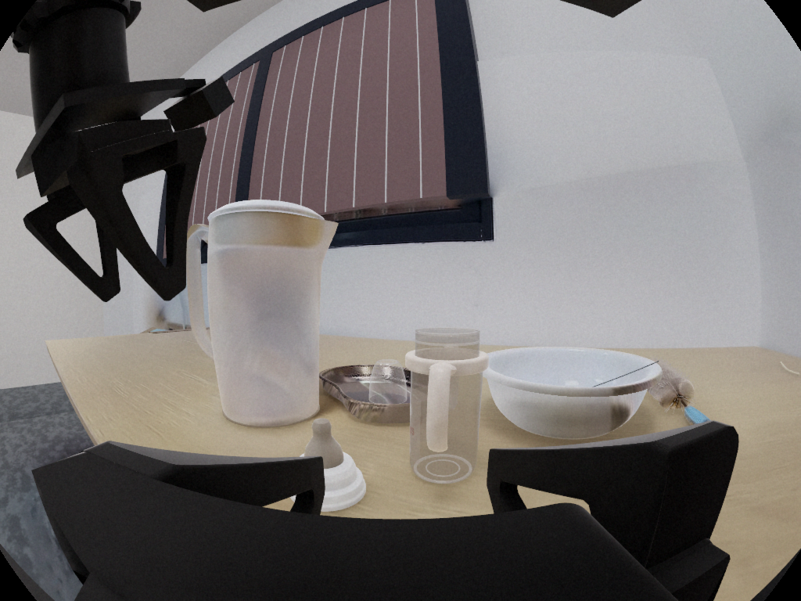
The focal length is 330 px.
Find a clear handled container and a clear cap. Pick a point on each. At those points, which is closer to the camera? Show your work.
Clear handled container: pixel (443, 399), depth: about 16.4 cm
Clear cap: pixel (386, 381), depth: about 36.0 cm
Depths: 16.4 < 36.0
Closer: clear handled container
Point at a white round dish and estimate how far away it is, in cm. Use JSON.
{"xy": [540, 393], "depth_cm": 22.7}
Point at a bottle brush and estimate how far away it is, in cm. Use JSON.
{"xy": [679, 392], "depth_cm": 25.3}
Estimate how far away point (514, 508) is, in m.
0.08
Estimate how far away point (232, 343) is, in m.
0.27
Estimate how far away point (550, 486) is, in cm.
5.5
